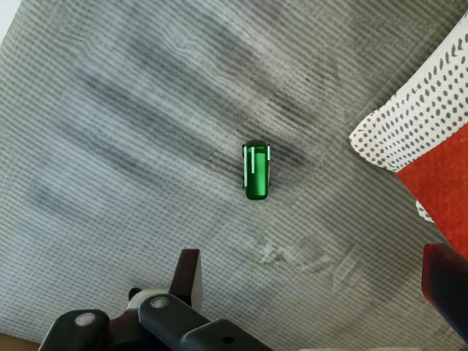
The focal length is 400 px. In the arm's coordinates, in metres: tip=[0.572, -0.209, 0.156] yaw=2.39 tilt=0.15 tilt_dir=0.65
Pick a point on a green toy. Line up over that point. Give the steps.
Green toy: at (254, 167)
Spot straight below the gripper: (270, 114)
Gap right in the picture ≈ -0.016 m
Gap up in the picture ≈ -0.042 m
Picture right, in the arm's axes = (cos(yaw), sin(yaw)) = (cos(2.39), sin(2.39)) = (-0.731, 0.683)
Picture up, in the arm's axes = (-sin(yaw), cos(yaw)) = (-0.683, -0.731)
Move = gap right × picture right + gap up × picture up = -0.016 × (-0.731, 0.683) + (-0.042) × (-0.683, -0.731) = (0.040, 0.020) m
Goal = tip + move = (0.572, -0.209) + (0.040, 0.020) = (0.612, -0.189) m
Length of the move = √(0.040² + 0.020²) = 0.045 m
Already lined up (within 0.02 m)? 0.045 ≥ 0.02, so no
